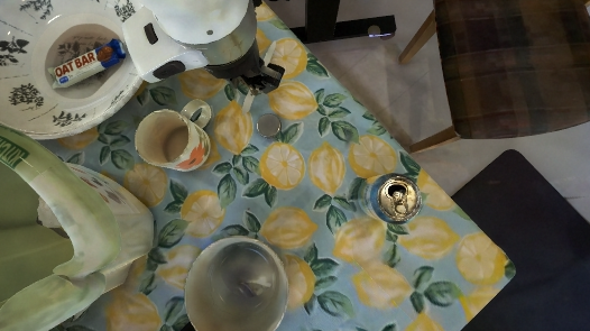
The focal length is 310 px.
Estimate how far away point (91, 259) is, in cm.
30.6
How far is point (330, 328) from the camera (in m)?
0.469
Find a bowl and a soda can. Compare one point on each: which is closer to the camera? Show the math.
Bowl: pixel (218, 281), depth ≈ 48.6 cm
Soda can: pixel (393, 205), depth ≈ 38.8 cm
Compare the depths: 38.8 < 48.6
Answer: soda can
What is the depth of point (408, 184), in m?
0.392
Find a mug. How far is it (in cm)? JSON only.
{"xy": [175, 144], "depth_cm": 53.0}
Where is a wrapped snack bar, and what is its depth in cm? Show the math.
Position in the image: (105, 55)
Edges: (52, 79), (124, 47)
Span in pixels = √((124 - 52)² + (79 - 47)²) = 79 px
Physical span ≈ 13.4 cm
Distance = focal length × physical span / span in pixels = 310 × 13.4 / 79 = 52.6 cm
